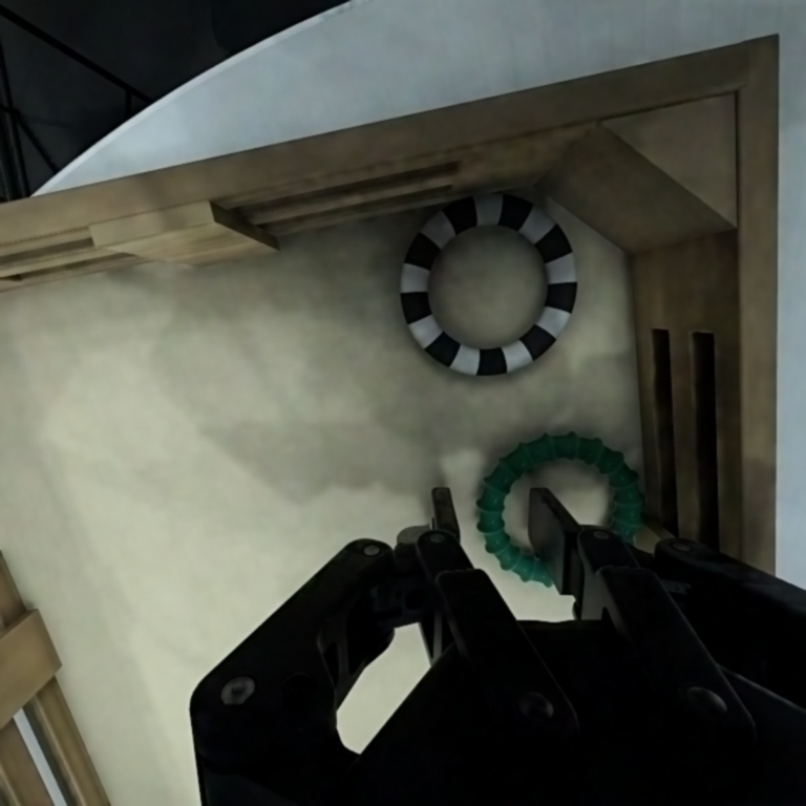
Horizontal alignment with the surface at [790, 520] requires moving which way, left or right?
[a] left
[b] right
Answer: b
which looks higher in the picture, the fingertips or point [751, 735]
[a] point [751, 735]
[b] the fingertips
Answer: b
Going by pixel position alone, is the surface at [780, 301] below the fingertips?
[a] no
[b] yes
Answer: a
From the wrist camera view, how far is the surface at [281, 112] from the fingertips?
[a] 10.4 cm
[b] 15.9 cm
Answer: b
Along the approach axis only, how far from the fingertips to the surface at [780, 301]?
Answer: 0.6 cm
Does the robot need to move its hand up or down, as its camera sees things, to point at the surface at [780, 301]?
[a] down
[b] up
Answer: b
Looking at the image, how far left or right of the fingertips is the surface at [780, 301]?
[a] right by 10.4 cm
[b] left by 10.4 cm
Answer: a
